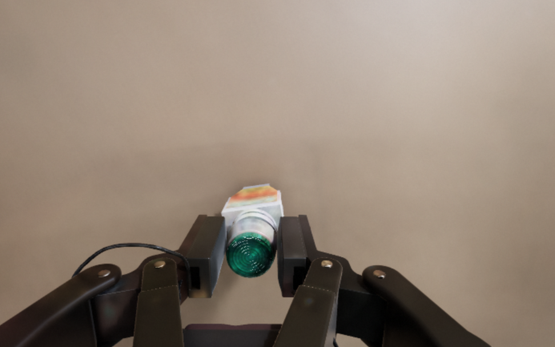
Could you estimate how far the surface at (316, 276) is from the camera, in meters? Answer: 0.109m
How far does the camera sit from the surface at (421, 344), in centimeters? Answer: 8.6cm
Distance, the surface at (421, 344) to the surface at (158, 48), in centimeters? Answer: 21.6cm
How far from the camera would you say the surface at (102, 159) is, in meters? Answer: 0.222m
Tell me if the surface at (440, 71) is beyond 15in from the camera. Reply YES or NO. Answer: NO
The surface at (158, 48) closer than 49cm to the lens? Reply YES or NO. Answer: YES
